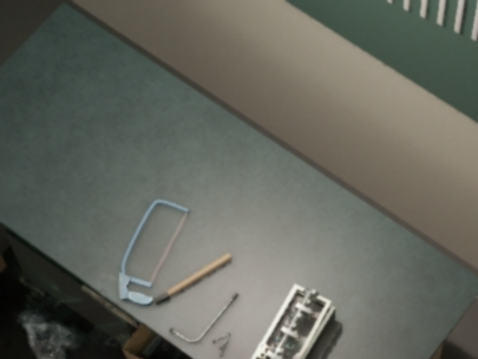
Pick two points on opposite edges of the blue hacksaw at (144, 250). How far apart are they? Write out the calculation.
Actual size ≈ 12.3 cm
Opposite edges: (128, 244), (165, 258)
Apparent size = sqrt((165 - 128)^2 + (258 - 244)^2) = 40 px
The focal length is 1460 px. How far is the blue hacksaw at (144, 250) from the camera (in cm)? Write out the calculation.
Distance = focal length * actual size / apparent size = 1460 * 12.3 / 40 = 448.9 cm
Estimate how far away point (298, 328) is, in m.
4.37
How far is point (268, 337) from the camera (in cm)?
439.0
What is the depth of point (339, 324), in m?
4.50
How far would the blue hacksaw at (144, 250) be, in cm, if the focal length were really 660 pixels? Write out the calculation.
Distance = focal length * actual size / apparent size = 660 * 12.3 / 40 = 203.0 cm
